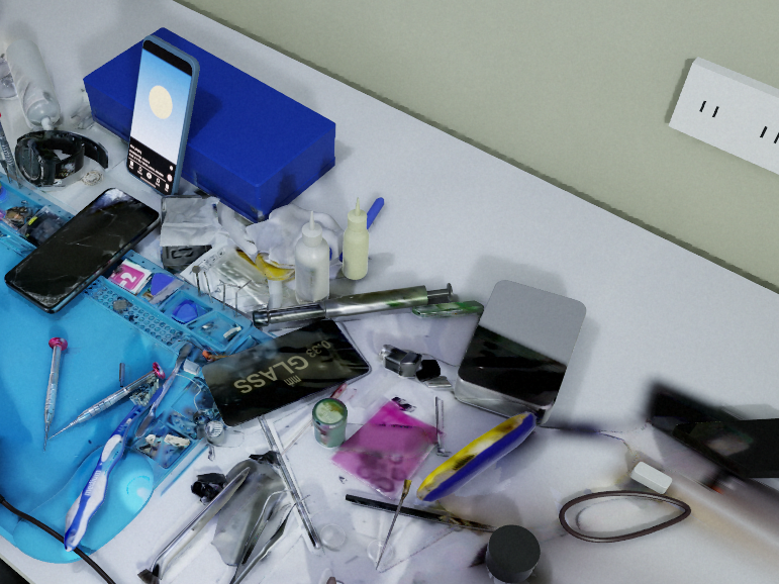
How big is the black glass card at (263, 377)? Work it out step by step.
True span ≈ 14.7 cm
Edges: (213, 398), (350, 342)
Span in the image = √((350 - 213)² + (398 - 342)²) = 148 px
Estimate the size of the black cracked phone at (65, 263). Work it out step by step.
True span ≈ 16.5 cm
Edges: (25, 298), (139, 200)
Span in the image = √((139 - 25)² + (298 - 200)²) = 150 px
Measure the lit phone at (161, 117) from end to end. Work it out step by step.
True span ≈ 16.2 cm
Edges: (152, 188), (172, 45)
Span in the image = √((172 - 152)² + (188 - 45)²) = 144 px
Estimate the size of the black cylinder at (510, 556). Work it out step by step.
True span ≈ 4.8 cm
Edges: (503, 581), (521, 526)
Span in the image = √((521 - 503)² + (581 - 526)²) = 58 px
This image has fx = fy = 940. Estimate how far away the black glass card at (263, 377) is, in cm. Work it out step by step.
Depth = focal length · true span / span in the image = 940 · 14.7 / 148 = 93.4 cm
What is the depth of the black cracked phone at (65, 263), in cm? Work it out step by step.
Depth = focal length · true span / span in the image = 940 · 16.5 / 150 = 103.4 cm
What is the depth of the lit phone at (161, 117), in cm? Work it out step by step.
Depth = focal length · true span / span in the image = 940 · 16.2 / 144 = 105.8 cm
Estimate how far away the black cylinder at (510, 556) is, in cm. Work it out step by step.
Depth = focal length · true span / span in the image = 940 · 4.8 / 58 = 77.8 cm
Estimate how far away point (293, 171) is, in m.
1.008
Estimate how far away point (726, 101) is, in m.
0.877
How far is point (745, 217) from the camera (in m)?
0.962
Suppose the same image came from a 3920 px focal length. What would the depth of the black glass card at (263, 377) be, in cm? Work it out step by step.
Depth = focal length · true span / span in the image = 3920 · 14.7 / 148 = 389.4 cm
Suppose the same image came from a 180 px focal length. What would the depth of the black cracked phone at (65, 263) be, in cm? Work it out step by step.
Depth = focal length · true span / span in the image = 180 · 16.5 / 150 = 19.8 cm
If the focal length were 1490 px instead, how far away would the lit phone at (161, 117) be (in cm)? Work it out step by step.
Depth = focal length · true span / span in the image = 1490 · 16.2 / 144 = 167.6 cm
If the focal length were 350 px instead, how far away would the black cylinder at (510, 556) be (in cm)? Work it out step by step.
Depth = focal length · true span / span in the image = 350 · 4.8 / 58 = 29.0 cm
